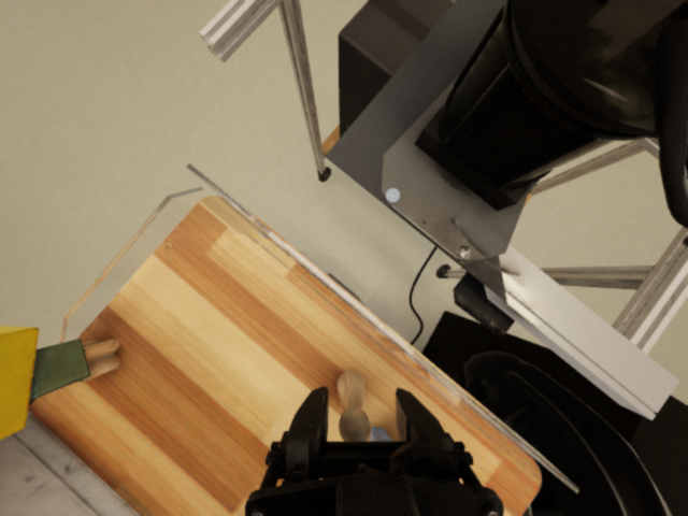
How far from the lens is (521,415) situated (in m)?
0.313

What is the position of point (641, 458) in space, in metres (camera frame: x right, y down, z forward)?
(0.330, 0.223, 0.234)

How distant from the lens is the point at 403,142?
0.171 m

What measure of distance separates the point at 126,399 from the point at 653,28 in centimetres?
37.6

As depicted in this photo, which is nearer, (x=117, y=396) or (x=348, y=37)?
(x=117, y=396)

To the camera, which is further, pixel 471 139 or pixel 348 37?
pixel 348 37

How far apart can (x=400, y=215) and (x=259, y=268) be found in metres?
0.132

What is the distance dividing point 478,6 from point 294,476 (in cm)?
35.2

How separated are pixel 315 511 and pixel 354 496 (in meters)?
0.020

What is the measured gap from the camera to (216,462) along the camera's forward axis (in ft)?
0.590

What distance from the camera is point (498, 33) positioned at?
0.101m

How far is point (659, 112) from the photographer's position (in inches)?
2.82

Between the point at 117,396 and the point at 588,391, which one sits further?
the point at 588,391

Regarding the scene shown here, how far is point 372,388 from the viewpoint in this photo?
18.6 cm

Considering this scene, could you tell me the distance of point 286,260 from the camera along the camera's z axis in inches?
7.57

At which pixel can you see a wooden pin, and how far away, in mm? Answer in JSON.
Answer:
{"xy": [352, 418], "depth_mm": 130}

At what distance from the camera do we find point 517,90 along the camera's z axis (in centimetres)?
9.4

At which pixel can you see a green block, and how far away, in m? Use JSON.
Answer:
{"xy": [53, 372], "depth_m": 0.141}

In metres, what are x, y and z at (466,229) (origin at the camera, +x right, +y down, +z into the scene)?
(0.098, -0.023, 0.168)
